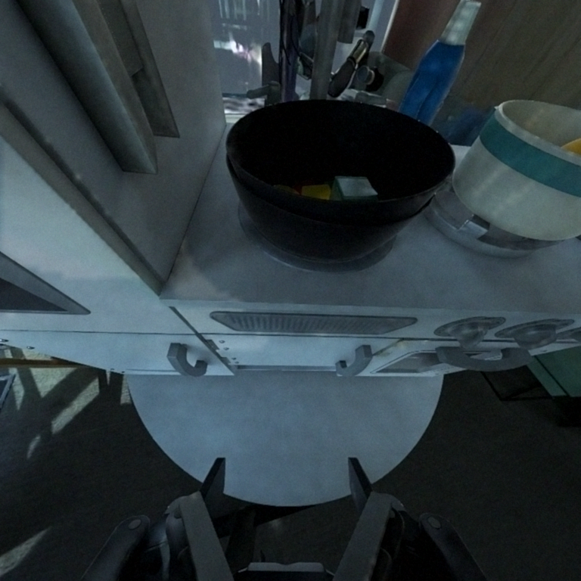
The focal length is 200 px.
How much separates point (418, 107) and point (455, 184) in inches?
4.49

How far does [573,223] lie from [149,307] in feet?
1.098

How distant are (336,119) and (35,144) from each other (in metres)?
0.234

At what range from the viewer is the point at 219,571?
0.069 m

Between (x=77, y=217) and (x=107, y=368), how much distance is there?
0.445 metres

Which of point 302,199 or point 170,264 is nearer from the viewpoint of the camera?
point 302,199

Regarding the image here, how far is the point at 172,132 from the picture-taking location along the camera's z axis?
12.0 centimetres

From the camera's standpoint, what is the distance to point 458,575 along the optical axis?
7.3 cm

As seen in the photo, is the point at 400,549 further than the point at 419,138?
No

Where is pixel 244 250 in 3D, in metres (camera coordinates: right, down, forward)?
(-0.040, -0.035, 0.174)

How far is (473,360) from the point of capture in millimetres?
258

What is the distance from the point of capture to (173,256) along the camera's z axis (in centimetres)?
16.1

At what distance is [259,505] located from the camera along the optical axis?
33.77 inches

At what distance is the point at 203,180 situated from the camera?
0.707 feet

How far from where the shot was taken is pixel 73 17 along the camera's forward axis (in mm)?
64

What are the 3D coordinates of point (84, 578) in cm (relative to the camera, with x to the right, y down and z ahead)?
(-7.5, 10.4, 7.2)

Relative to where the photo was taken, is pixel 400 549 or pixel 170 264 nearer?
pixel 400 549
